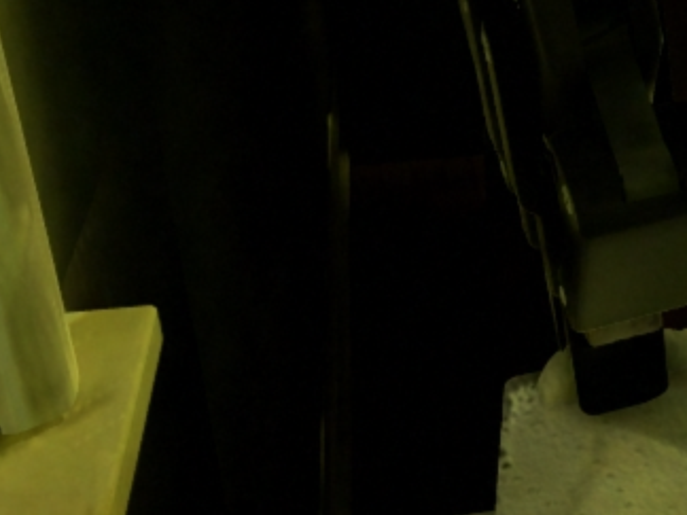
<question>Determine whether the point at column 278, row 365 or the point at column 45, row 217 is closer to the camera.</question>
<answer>point at column 45, row 217</answer>
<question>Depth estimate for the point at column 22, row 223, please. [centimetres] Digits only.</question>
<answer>40</answer>
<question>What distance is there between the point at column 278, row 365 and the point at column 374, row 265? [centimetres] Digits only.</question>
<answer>103</answer>
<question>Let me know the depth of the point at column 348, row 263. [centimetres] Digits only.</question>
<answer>229</answer>
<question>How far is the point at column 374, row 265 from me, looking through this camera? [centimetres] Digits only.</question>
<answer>231</answer>
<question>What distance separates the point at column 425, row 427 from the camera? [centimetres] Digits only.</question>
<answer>189</answer>
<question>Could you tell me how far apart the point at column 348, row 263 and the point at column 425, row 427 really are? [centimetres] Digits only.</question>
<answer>47</answer>
